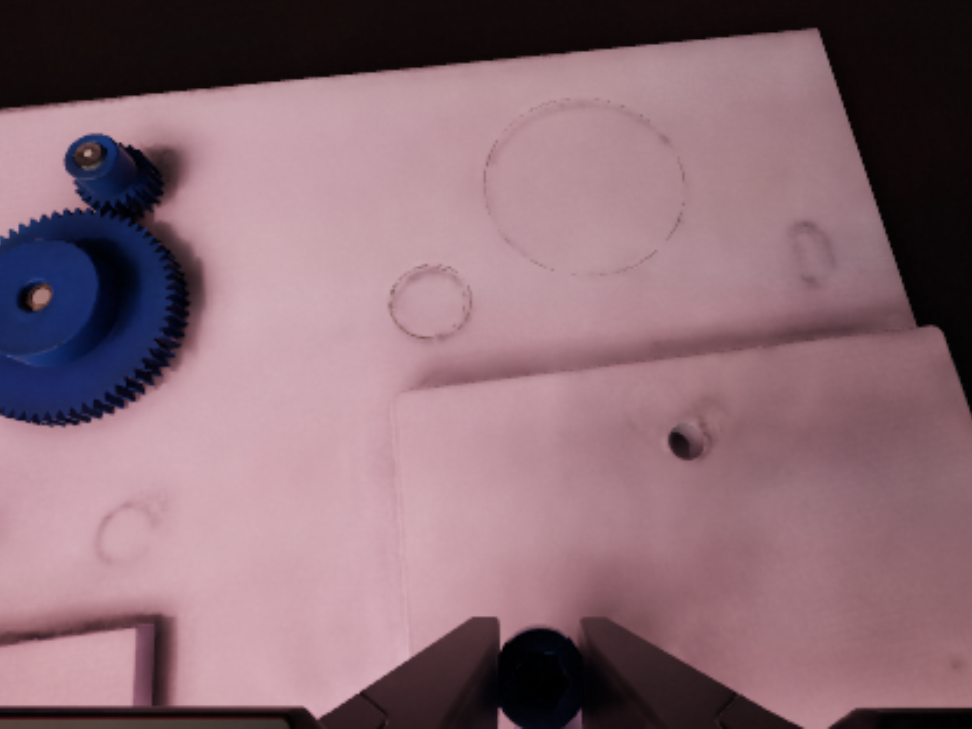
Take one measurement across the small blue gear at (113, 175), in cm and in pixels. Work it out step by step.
True size ≈ 2.0 cm
Opposite edges: (100, 209), (125, 147)
Size in the image = √((125 - 100)² + (209 - 147)²) = 67 px
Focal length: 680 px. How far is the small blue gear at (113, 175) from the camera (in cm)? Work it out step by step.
Depth = focal length · true size / size in the image = 680 · 2.0 / 67 = 20.3 cm
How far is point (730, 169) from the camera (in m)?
0.22
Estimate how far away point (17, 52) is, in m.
0.24
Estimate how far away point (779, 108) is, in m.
0.22
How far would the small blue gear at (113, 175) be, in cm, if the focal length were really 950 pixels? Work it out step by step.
Depth = focal length · true size / size in the image = 950 · 2.0 / 67 = 28.4 cm
